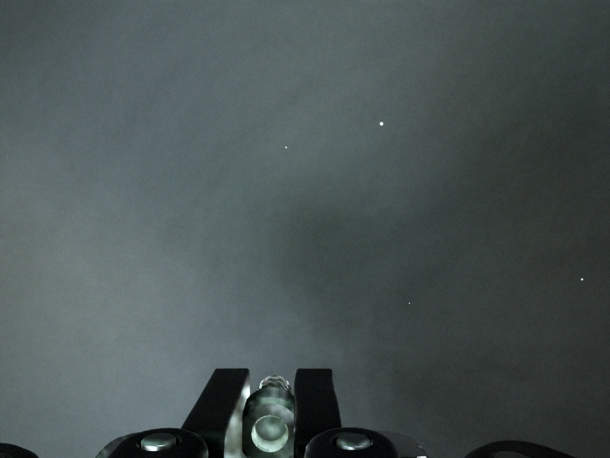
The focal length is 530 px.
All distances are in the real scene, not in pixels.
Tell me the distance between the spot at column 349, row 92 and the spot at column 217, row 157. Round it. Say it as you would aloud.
Four centimetres.
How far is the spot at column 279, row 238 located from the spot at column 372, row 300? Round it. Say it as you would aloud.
Four centimetres.
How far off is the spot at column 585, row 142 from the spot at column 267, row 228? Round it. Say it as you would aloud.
Ten centimetres.
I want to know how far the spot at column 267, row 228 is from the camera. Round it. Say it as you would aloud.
Sixteen centimetres.
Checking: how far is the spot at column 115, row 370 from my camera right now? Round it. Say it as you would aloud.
Seventeen centimetres.
